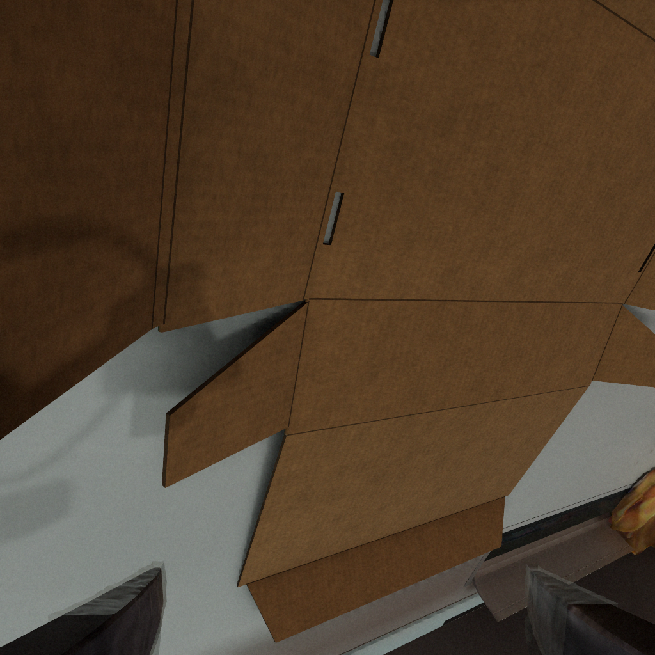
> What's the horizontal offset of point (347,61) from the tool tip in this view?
right 0.5 cm
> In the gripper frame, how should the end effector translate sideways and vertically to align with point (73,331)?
left 6.8 cm; up 5.4 cm
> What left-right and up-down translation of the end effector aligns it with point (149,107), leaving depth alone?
left 5.0 cm; up 11.1 cm
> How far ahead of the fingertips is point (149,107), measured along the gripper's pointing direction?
3.5 cm
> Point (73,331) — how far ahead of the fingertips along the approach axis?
2.3 cm
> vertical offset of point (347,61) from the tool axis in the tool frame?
up 14.7 cm
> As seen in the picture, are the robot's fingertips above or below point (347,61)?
below
